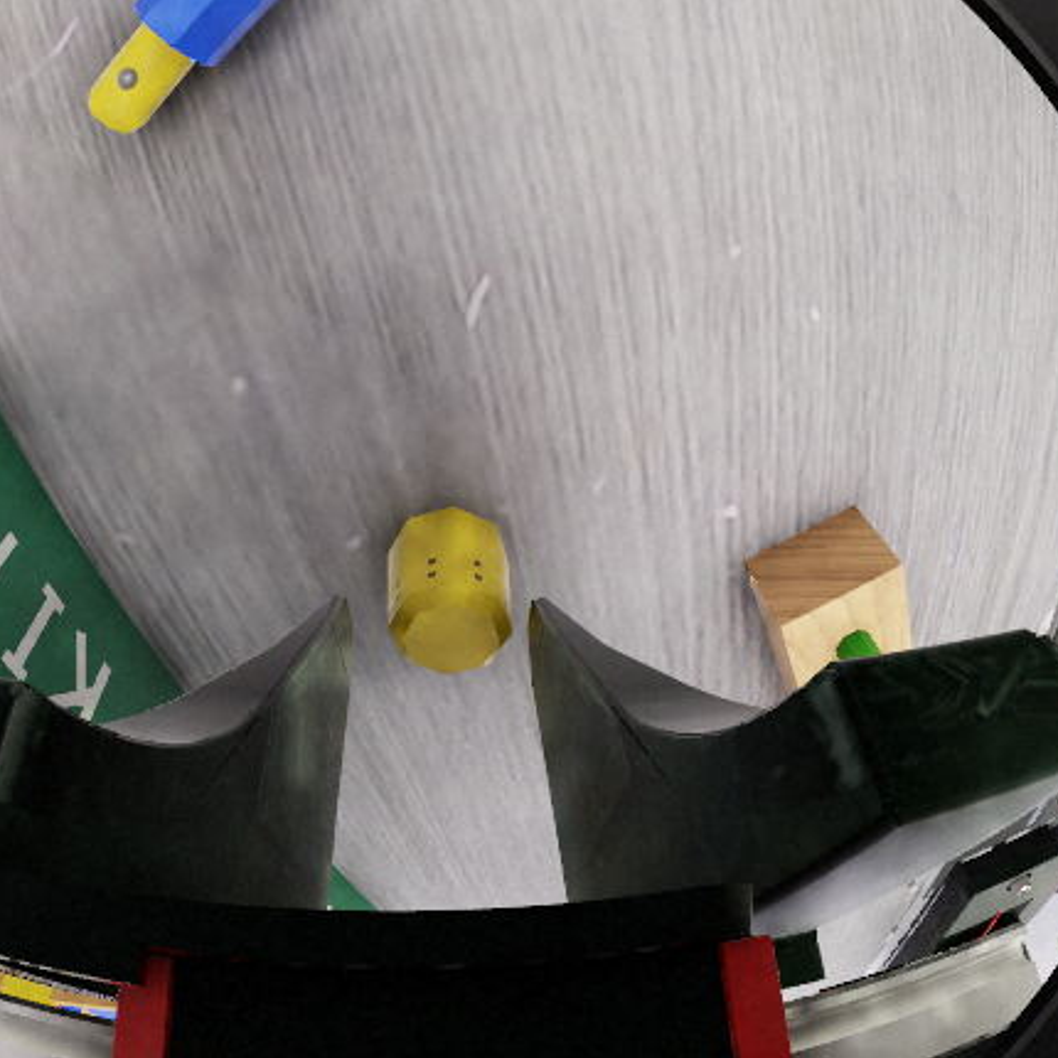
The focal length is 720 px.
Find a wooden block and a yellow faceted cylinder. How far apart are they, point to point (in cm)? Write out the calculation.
Wooden block: at (810, 574), depth ≈ 15.2 cm
Yellow faceted cylinder: at (446, 586), depth ≈ 13.5 cm
Offset in the image plane ≈ 8.3 cm
Depth offset = 15.2 − 13.5 = 1.7 cm
Straight-line distance = √(offset in the image plane² + depth offset²) = √(8.3² + 1.7²) = 8.5 cm
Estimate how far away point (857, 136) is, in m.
0.118
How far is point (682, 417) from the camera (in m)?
0.148
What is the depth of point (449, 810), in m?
0.216
